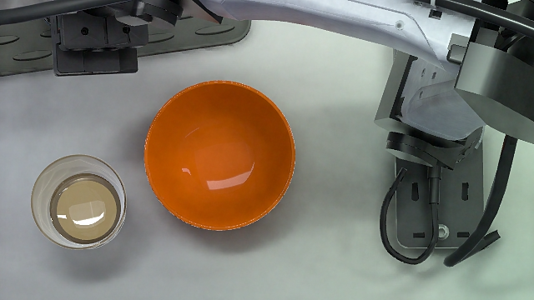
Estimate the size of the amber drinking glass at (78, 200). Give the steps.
Real size ≈ 7.4 cm
Edges: (78, 154), (78, 249)
Size in the image = 249 − 154 = 95 px
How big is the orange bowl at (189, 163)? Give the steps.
Real size ≈ 11.8 cm
Edges: (166, 209), (272, 102)
Size in the image = √((272 − 166)² + (209 − 102)²) = 151 px
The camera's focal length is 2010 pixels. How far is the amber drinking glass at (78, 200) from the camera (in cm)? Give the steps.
Depth = focal length × real size ÷ size in the image = 2010 × 7.4 ÷ 95 = 156.6 cm
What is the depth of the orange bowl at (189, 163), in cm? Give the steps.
Depth = focal length × real size ÷ size in the image = 2010 × 11.8 ÷ 151 = 157.1 cm
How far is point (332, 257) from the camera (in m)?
1.619
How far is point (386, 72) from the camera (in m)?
1.637
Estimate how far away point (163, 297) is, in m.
1.614
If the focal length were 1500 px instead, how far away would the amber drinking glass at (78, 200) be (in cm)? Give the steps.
Depth = focal length × real size ÷ size in the image = 1500 × 7.4 ÷ 95 = 116.8 cm
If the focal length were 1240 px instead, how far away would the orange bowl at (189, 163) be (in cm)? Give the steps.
Depth = focal length × real size ÷ size in the image = 1240 × 11.8 ÷ 151 = 96.9 cm
